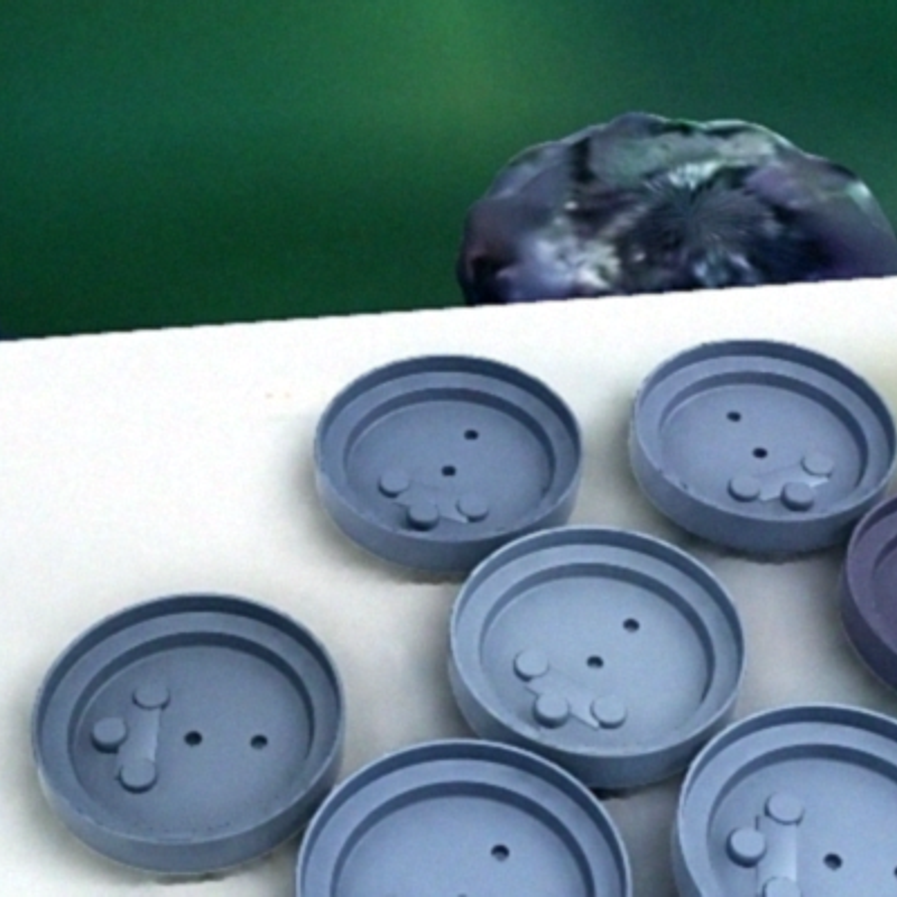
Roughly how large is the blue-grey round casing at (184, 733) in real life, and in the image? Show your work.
Actual span ≈ 6.5 cm
Endpoints: (31, 733), (347, 733)
Apparent span = 347 - 31 = 316 px
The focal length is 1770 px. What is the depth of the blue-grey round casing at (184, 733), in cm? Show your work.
Distance = focal length * actual span / apparent span = 1770 * 6.5 / 316 = 36.4 cm
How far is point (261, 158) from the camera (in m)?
1.811
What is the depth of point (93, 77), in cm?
191.2
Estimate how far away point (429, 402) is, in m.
0.444
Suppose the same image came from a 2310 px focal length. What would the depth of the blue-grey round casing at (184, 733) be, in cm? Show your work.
Distance = focal length * actual span / apparent span = 2310 * 6.5 / 316 = 47.5 cm
